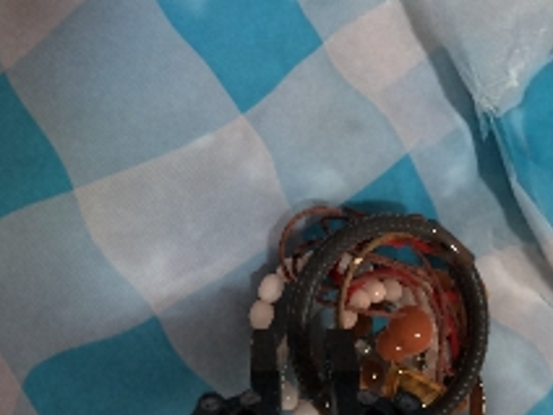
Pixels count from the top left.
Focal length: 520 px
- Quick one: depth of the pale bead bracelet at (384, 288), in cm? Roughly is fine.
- Close to 19 cm.
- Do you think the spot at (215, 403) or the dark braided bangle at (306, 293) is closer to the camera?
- The spot at (215, 403) is the nearer one.
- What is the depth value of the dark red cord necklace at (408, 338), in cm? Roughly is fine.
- The depth is 18 cm.
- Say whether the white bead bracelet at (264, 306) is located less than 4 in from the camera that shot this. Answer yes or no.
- No.
